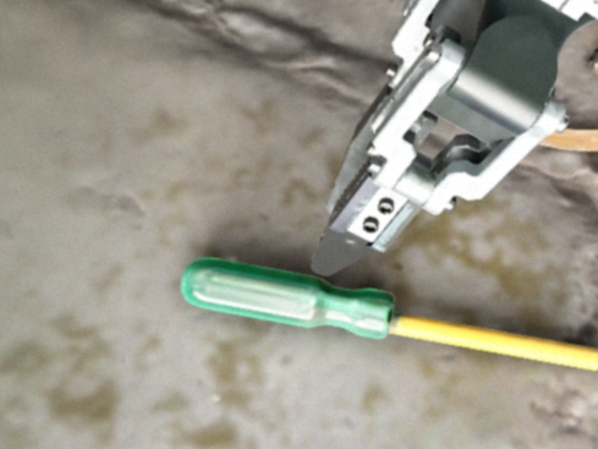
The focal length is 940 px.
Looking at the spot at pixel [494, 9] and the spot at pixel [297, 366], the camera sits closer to the spot at pixel [494, 9].
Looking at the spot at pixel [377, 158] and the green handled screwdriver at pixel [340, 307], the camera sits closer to the spot at pixel [377, 158].
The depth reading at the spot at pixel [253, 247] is 15.6 inches.
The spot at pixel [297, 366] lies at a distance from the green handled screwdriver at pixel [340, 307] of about 1.2 inches.
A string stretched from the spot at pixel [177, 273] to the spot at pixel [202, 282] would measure 1.1 inches.
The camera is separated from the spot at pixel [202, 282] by 14.5 inches.
